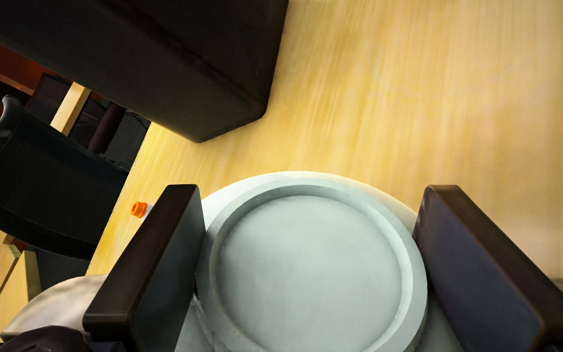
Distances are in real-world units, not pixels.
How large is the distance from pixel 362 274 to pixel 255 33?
1.160ft

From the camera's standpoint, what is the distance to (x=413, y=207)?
196 millimetres

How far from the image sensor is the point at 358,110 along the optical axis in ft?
0.857

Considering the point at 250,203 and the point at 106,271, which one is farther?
the point at 106,271

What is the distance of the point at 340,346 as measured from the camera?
2.45 inches

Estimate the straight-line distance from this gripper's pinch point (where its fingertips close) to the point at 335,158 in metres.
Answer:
0.182

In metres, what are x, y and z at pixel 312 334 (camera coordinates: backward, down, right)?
(-0.064, 0.033, 0.007)

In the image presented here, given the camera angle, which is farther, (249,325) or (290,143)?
(290,143)

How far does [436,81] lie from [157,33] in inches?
9.19

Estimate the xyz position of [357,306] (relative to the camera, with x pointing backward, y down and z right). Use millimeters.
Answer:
(-68, 29, 17)

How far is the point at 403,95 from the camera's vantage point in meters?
0.236

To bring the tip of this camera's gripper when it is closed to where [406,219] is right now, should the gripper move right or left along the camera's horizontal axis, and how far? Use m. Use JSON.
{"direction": "right", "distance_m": 0.030}

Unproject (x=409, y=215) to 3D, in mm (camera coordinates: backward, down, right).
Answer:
(-95, 12, 40)

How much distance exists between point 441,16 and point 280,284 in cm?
26.1

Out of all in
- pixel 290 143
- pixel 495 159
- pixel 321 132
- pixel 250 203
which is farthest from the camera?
pixel 290 143

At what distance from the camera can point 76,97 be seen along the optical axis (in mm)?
1655

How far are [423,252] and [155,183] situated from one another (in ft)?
1.592

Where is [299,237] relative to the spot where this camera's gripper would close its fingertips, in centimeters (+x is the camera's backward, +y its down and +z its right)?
(0.0, 0.9, -0.2)

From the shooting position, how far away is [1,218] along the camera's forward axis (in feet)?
1.638

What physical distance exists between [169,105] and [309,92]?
6.60 inches

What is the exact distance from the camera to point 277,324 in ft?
0.214

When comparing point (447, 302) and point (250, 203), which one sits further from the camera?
point (250, 203)

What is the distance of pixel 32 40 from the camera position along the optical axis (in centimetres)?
28.9

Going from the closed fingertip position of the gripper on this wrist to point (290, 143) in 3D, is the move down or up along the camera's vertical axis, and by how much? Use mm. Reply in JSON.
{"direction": "up", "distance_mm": 40}

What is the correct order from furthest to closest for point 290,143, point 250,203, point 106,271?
point 106,271, point 290,143, point 250,203

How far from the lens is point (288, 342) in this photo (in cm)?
6.3

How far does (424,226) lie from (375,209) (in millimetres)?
14
